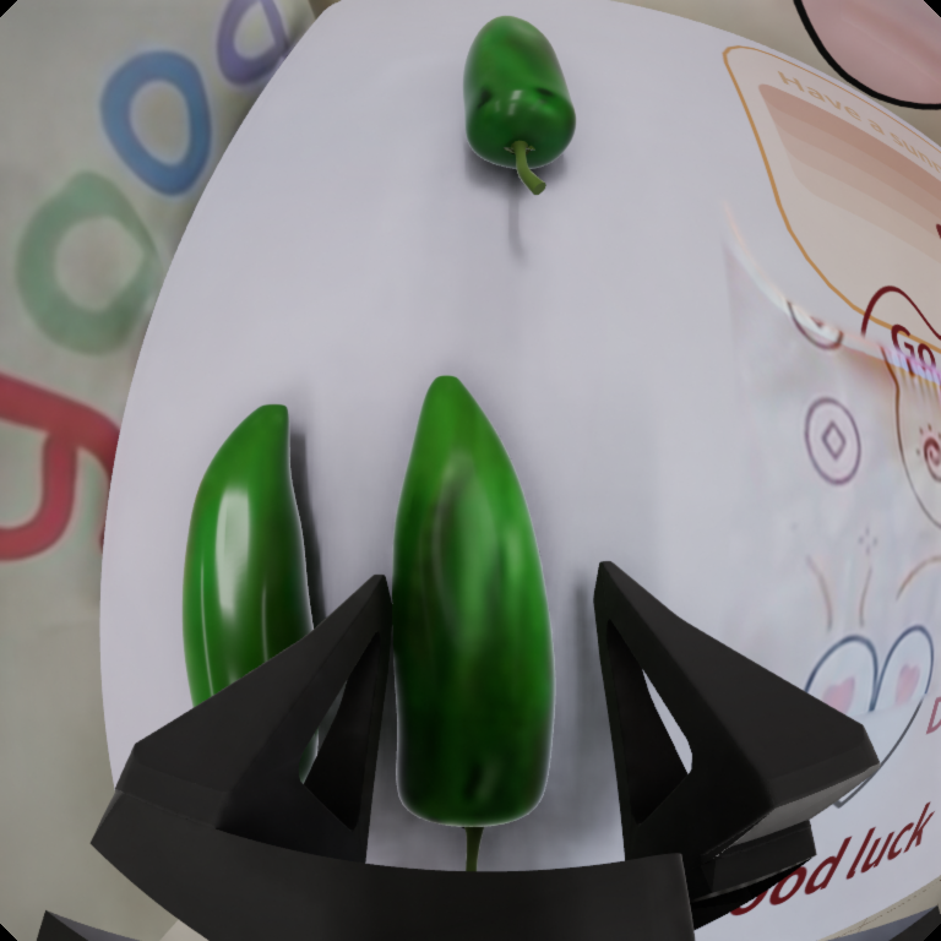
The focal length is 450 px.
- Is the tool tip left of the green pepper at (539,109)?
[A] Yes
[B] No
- [A]
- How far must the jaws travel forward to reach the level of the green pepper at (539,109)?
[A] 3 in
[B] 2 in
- [A]
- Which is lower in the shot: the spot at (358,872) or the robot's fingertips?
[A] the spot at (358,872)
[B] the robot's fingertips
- [A]
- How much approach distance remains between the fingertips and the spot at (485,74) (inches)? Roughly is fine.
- 4 in.
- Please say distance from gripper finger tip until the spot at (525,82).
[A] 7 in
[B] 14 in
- [A]
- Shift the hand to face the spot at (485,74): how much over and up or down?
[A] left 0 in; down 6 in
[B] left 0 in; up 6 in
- [B]
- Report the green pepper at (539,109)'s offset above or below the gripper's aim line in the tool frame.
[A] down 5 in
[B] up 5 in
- [B]
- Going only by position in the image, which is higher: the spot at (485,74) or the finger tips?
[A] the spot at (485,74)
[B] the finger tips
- [A]
